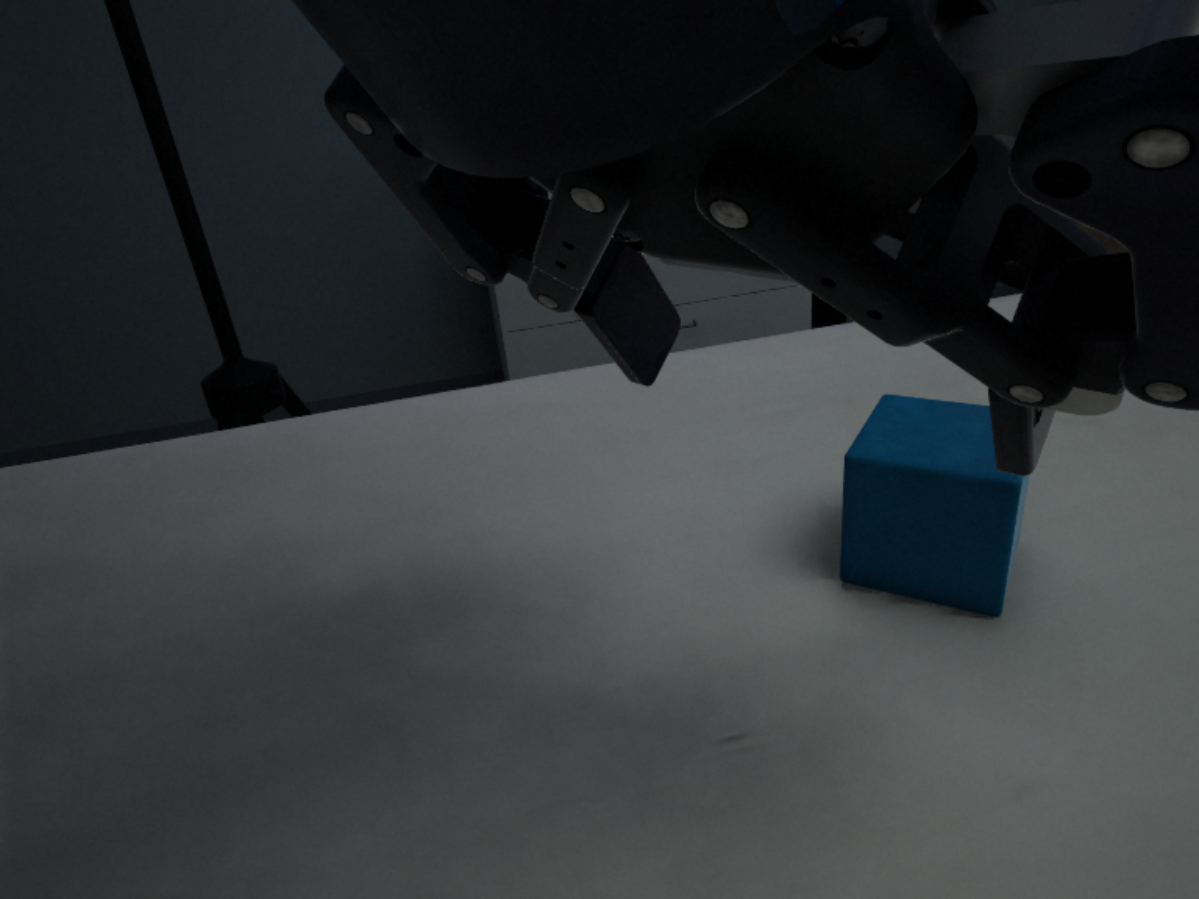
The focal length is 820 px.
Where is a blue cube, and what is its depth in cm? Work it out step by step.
Position in the image: (909, 525)
Endpoints: (916, 599), (947, 401)
Apparent span = √((947 - 916)² + (599 - 401)²) = 200 px
Real span ≈ 6.7 cm
Distance from the camera = focal length × real span / apparent span = 820 × 6.7 / 200 = 27.5 cm
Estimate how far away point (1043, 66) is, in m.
0.09
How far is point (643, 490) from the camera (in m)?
0.34
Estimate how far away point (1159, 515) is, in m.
0.29
